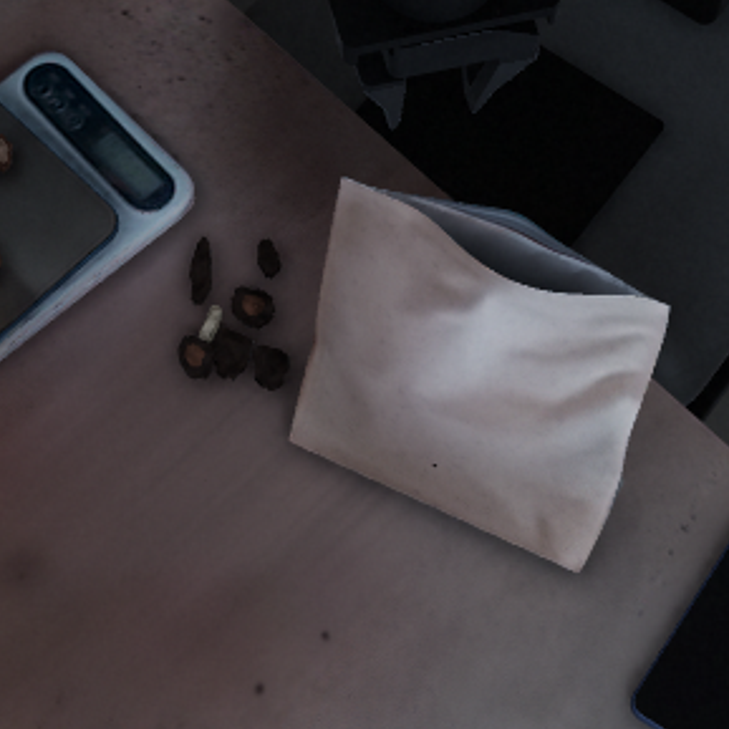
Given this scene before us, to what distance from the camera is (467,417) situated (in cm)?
132.0

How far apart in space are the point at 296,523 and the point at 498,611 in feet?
0.40

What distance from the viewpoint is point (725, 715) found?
1.38m

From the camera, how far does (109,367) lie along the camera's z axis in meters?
1.46

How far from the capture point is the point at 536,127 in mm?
1982

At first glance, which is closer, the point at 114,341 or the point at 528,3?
the point at 528,3

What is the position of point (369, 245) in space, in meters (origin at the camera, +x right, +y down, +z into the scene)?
(0.003, -0.060, 1.290)

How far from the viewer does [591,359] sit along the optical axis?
1.27 metres

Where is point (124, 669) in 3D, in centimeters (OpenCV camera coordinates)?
(-13.0, 16.6, 138.6)

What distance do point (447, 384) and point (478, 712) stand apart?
193mm

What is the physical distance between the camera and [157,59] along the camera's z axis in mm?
1541

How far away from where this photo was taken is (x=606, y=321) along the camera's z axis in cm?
125.2

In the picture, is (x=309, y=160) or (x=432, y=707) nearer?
(x=432, y=707)

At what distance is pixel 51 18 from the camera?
5.084 ft

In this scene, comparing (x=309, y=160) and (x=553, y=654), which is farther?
(x=309, y=160)

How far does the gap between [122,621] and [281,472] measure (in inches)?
4.86

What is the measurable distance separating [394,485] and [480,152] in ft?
1.96
